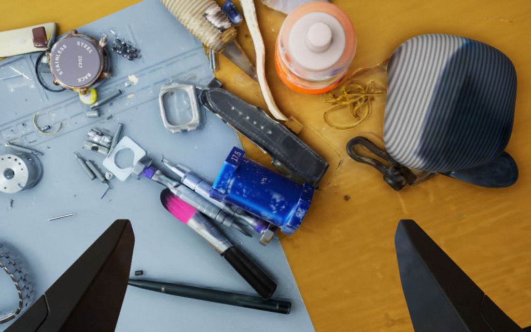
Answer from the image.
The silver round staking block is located 292 mm from the end effector's fingertips.
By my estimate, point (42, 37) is 349 mm from the camera.
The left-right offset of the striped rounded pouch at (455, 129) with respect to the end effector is 134 mm right.
